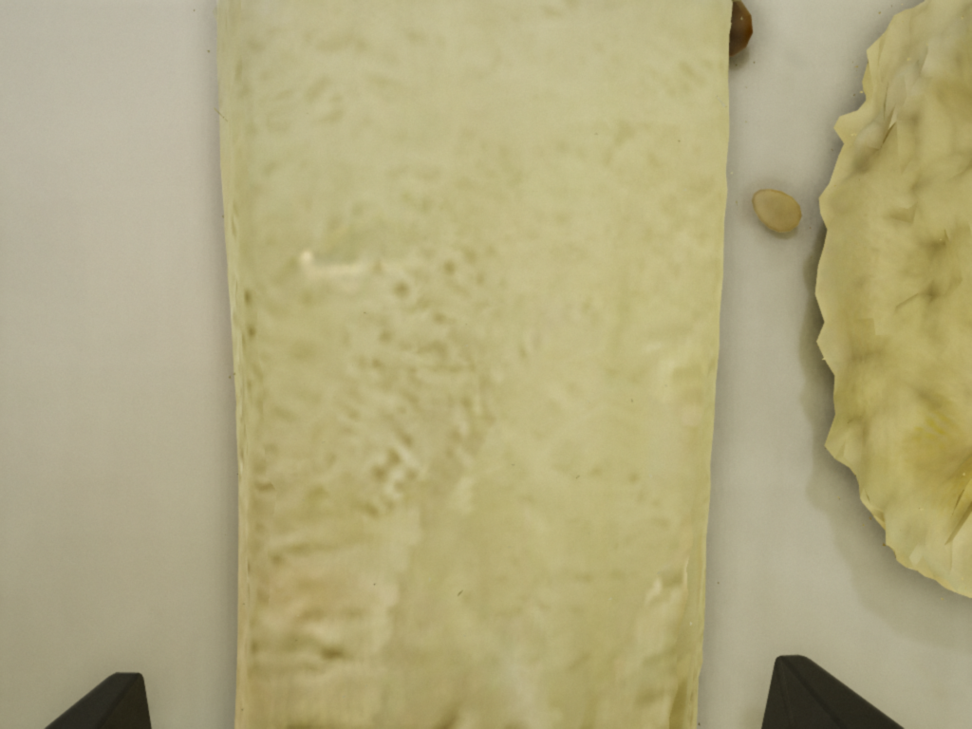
Looking through the wrist camera, the vertical separation between the gripper's forward line and the spot at pixel [924, 75] is two inches up.
In the wrist camera frame, the gripper points at the tan seed seen at [765, 205] by going up.
The arm's lateral step to align the jaws with the tan seed seen at [765, 205] is two inches to the right.
For the fingertips to be even with the spot at pixel [924, 75], the arm must advance two inches.
The spot at pixel [786, 622] sits three inches from the gripper's fingertips.
